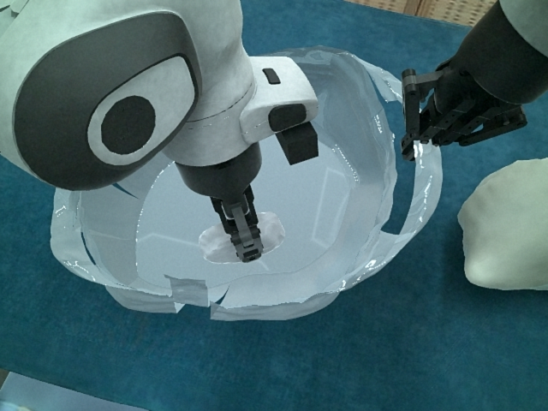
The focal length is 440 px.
From the viewpoint of this photo, the spot at (521, 393) is 0.451 m away.
From the viewpoint of this photo, the spot at (160, 59) is 0.223 m away.
From the viewpoint of this photo, the spot at (479, 396) is 0.447 m away.
From the viewpoint of this photo, the spot at (261, 25) is 0.721 m away.
